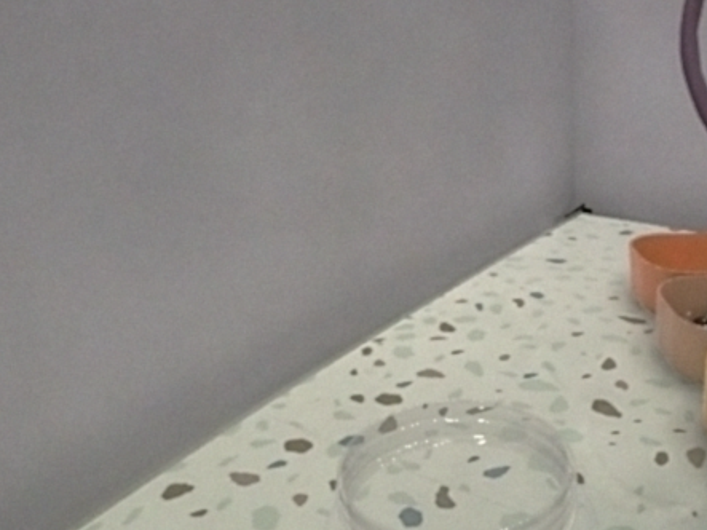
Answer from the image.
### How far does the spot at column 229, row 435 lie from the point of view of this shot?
Approx. 424 millimetres

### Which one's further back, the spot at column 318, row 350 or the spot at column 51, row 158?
The spot at column 318, row 350

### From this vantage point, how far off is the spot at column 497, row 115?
Approx. 686 millimetres

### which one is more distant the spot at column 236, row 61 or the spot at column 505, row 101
The spot at column 505, row 101

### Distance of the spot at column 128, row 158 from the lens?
Approx. 394 millimetres

